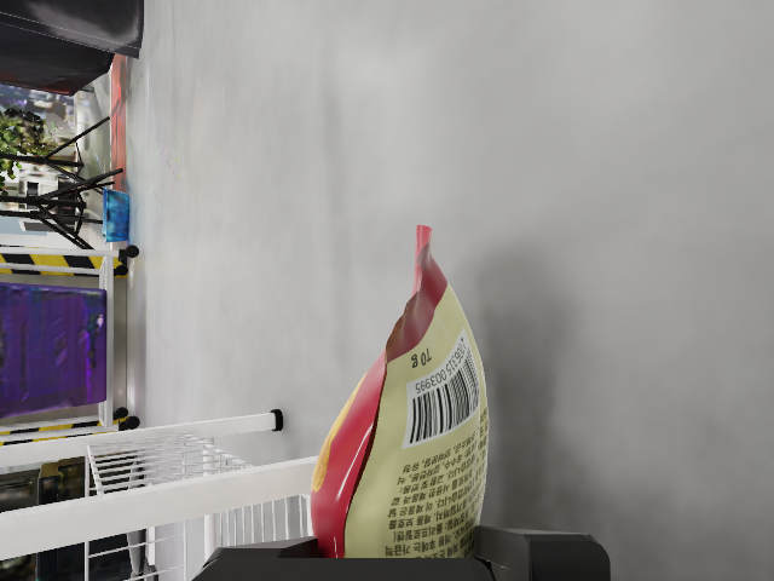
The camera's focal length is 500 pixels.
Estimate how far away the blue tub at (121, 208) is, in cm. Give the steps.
True span ~ 18.1 cm
Edges: (116, 190), (116, 241)
Span in the image = 241 - 190 = 51 px
Depth = focal length * true span / span in the image = 500 * 18.1 / 51 = 177.5 cm
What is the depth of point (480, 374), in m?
0.186
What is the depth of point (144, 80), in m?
1.464
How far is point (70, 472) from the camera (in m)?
1.489
